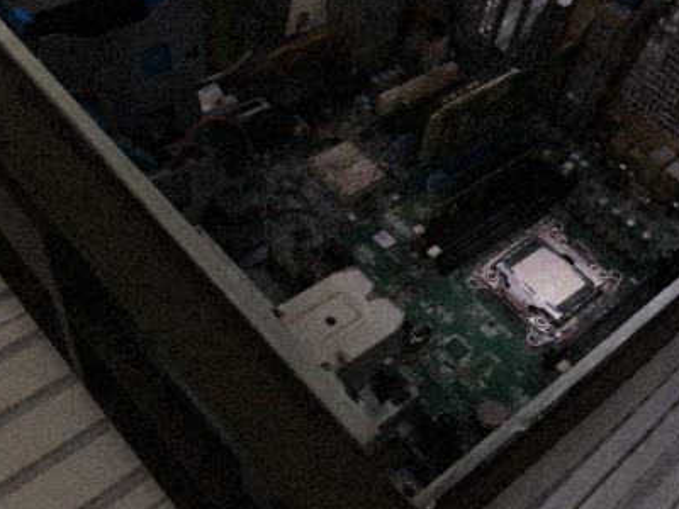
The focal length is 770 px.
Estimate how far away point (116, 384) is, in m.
0.455
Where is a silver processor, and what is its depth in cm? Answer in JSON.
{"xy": [542, 280], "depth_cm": 53.5}
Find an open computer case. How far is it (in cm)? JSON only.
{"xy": [319, 352], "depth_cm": 38.8}
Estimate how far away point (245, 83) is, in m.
0.532
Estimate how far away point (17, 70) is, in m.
0.380
